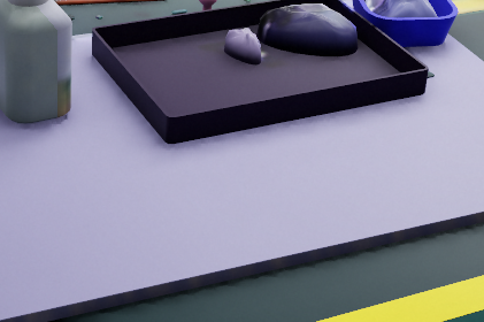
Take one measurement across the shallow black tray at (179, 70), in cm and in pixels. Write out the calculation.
Actual span ≈ 29.5 cm
Edge pixels: (119, 87), (399, 45)
Apparent span = √((399 - 119)² + (87 - 45)²) = 283 px
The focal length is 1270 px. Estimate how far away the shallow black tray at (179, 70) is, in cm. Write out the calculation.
Distance from the camera = focal length · actual span / apparent span = 1270 · 29.5 / 283 = 132.4 cm
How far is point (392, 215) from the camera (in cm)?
106.1
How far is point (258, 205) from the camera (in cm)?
106.3
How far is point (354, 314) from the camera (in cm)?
95.8
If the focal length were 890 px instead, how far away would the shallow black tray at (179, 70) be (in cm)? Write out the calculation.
Distance from the camera = focal length · actual span / apparent span = 890 · 29.5 / 283 = 92.8 cm
